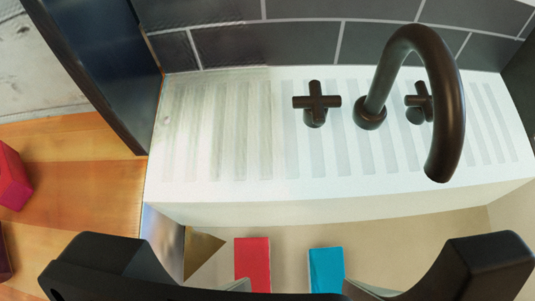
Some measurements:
(1) vertical offset of the red arch block at (6,161) from the tool axis in the tool frame (mm)?
Solution: 51 millimetres up
(2) To grab the red arch block at (6,161), do I steer left or right?
Solution: left
(3) How far does the hand have to reach forward to get level with the spot at pixel (490,216) (mm)?
Solution: roughly 113 millimetres
(4) teleop check: sideways distance from claw to the spot at pixel (490,216) (mm)?
Solution: 224 millimetres right
(5) How far must you still advance to be level with the red arch block at (6,161) (mm)?
Solution: roughly 35 millimetres
